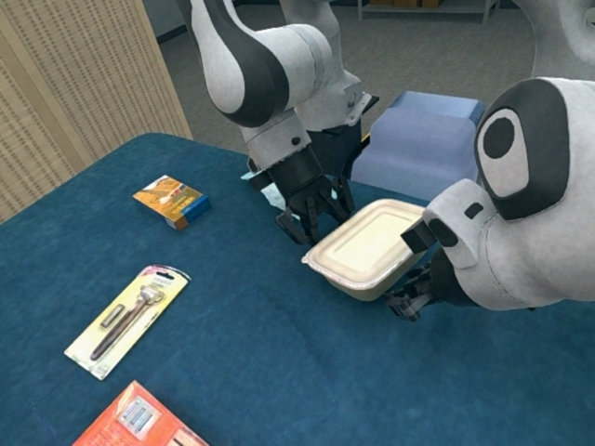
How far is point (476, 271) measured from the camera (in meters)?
0.341

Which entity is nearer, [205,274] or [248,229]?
[205,274]

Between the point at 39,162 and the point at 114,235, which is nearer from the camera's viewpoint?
the point at 114,235

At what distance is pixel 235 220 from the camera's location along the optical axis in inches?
29.10

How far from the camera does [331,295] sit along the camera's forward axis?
581 millimetres

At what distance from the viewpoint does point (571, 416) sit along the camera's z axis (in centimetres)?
41.9

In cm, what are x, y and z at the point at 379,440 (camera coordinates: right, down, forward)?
(9.3, 24.6, 42.8)

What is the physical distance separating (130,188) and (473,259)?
0.770 m

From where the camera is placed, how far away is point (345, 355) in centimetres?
50.7

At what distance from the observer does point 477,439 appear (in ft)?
1.362

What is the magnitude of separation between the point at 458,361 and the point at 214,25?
19.23 inches

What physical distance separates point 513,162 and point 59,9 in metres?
1.344

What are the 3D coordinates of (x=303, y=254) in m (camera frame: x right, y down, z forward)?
(0.010, 0.053, 0.650)

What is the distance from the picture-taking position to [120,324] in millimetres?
573

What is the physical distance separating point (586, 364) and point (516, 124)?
35.1 centimetres

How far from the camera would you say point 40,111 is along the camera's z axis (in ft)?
3.740

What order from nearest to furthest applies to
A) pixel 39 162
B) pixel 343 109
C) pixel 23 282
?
pixel 23 282
pixel 343 109
pixel 39 162
